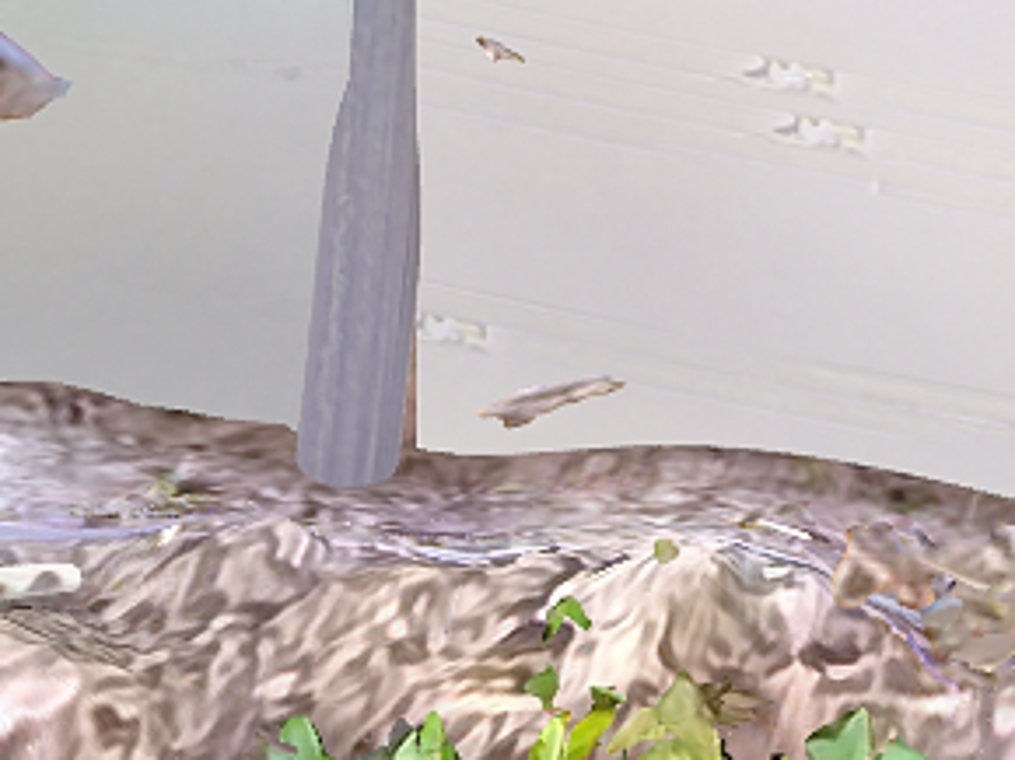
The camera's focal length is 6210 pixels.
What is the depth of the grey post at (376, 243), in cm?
178.3
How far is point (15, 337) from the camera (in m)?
1.88
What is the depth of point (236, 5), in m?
1.79
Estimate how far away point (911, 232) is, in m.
1.78
